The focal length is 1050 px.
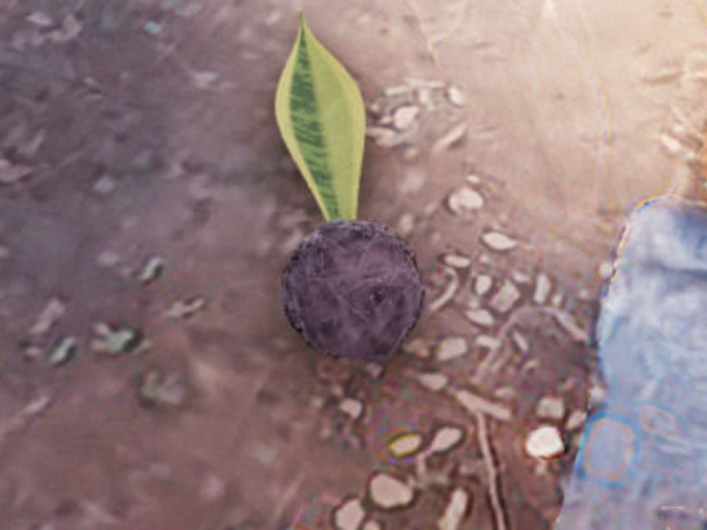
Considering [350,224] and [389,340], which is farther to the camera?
[350,224]

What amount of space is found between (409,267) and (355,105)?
10.3 centimetres

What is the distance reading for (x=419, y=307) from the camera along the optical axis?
354mm

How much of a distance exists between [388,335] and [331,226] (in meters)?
0.044

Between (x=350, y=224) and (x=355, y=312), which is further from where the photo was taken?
(x=350, y=224)

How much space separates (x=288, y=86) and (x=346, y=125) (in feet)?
0.118

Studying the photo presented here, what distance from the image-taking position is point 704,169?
0.415 metres

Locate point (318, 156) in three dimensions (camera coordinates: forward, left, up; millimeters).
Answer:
(416, 14, 43)

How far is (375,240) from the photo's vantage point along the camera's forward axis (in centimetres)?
35.2

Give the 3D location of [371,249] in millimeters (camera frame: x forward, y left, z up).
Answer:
(347, -6, 5)

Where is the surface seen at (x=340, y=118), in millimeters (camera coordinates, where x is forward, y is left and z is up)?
(431, 5, 60)

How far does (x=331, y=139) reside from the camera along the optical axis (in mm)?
425

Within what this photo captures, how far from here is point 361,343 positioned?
1.126 ft

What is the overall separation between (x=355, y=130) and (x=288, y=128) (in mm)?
27

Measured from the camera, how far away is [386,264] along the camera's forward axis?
34.7 cm

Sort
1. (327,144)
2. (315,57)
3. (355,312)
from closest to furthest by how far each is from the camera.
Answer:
(355,312) < (327,144) < (315,57)

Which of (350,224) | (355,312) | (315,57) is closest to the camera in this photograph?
(355,312)

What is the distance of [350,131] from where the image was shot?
420mm

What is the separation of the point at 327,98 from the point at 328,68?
0.054 feet

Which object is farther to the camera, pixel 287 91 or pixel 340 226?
pixel 287 91

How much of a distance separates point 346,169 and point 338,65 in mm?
67

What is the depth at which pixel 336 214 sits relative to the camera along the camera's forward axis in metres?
0.385

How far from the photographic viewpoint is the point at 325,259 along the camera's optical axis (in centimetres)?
34.7
